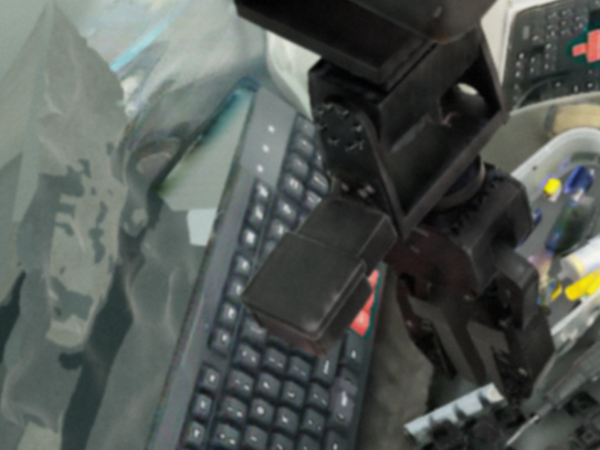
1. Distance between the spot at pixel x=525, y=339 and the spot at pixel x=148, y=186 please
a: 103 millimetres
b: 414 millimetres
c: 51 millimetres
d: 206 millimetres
b: 414 millimetres
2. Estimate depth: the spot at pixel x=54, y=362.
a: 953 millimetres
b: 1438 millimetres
a: 953 millimetres
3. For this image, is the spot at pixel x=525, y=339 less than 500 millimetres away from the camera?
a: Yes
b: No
b: No
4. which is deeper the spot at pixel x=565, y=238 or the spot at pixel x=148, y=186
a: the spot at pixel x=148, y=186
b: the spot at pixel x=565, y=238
a: the spot at pixel x=148, y=186
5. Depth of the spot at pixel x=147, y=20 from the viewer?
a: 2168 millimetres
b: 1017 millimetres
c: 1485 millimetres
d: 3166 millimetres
b: 1017 millimetres
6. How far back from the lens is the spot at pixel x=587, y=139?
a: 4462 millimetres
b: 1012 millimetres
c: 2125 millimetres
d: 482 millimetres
b: 1012 millimetres
